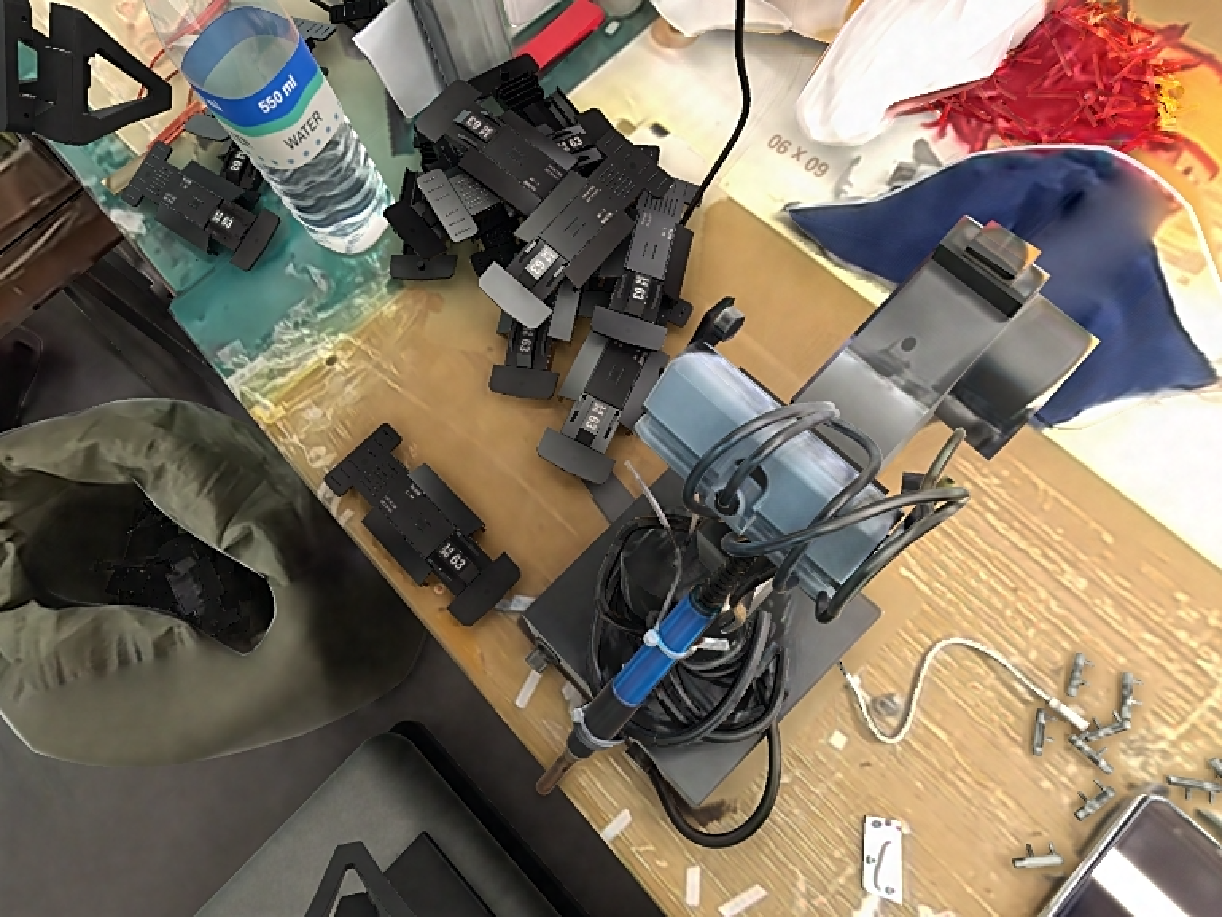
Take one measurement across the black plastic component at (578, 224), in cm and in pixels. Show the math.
True size: about 12.8 cm
Edge pixels: (502, 310), (644, 152)
Apparent size = sqrt((644 - 502)^2 + (310 - 152)^2) = 212 px
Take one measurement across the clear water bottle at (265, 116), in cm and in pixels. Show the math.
True size: about 6.2 cm
Edge pixels: (234, 140), (322, 74)
Apparent size = sqrt((322 - 234)^2 + (140 - 74)^2) = 110 px
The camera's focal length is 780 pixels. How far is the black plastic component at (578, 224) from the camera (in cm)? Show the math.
Distance = focal length * true size / apparent size = 780 * 12.8 / 212 = 47.1 cm
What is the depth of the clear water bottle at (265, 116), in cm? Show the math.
Distance = focal length * true size / apparent size = 780 * 6.2 / 110 = 44.0 cm
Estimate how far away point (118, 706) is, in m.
0.739
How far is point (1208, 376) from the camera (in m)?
0.417
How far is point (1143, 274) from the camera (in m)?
0.420
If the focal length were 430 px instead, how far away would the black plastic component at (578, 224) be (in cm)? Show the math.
Distance = focal length * true size / apparent size = 430 * 12.8 / 212 = 26.0 cm
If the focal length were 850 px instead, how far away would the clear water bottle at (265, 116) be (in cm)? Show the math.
Distance = focal length * true size / apparent size = 850 * 6.2 / 110 = 47.9 cm
